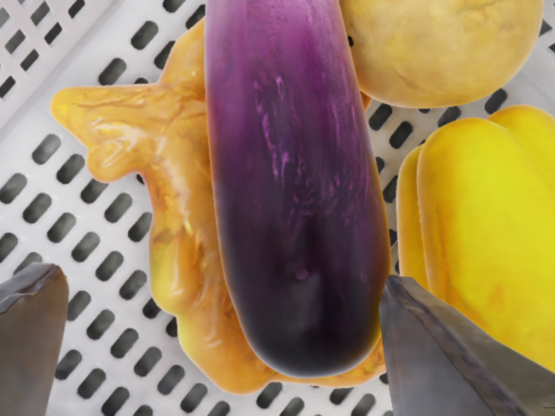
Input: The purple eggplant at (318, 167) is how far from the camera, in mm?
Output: 192mm
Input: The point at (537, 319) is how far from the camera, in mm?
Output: 200mm
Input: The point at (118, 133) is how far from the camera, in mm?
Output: 222mm
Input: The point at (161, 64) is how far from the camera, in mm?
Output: 257mm
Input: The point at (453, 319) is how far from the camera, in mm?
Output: 120mm
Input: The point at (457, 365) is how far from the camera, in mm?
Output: 103mm
